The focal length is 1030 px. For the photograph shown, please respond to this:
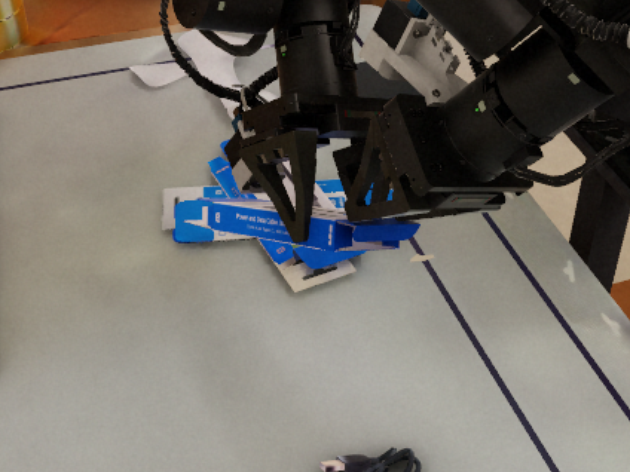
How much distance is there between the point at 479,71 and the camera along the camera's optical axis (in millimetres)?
674

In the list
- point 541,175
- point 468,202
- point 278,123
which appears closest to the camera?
point 541,175

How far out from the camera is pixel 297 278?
0.92m

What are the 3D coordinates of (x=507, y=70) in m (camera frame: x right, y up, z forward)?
(0.111, 0.096, 0.590)

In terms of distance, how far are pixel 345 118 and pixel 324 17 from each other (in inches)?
2.98

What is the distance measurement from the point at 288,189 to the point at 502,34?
47.4 cm

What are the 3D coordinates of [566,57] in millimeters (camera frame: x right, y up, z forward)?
(138, 98, 559)

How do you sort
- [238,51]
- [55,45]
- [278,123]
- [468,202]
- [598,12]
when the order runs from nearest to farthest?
[598,12] → [468,202] → [278,123] → [238,51] → [55,45]

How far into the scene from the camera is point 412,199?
2.082ft

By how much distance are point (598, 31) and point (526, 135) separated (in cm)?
10.1

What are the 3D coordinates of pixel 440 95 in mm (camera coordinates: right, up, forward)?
(79, 89, 647)

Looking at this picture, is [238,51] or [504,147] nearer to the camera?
[504,147]

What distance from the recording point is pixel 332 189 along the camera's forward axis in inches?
40.29

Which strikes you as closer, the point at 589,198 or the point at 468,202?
the point at 468,202

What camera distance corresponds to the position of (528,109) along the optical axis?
0.58 metres

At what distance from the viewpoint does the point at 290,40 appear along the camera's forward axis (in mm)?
744

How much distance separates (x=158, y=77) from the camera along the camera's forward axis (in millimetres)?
1184

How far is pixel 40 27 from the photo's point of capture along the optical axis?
1.27 m

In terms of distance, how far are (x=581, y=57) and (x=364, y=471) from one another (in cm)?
35.7

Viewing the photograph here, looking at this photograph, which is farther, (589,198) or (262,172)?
(589,198)

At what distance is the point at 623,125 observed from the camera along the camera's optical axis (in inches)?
23.18

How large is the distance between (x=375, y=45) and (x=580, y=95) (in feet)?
0.56

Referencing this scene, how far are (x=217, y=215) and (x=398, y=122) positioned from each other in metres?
0.23
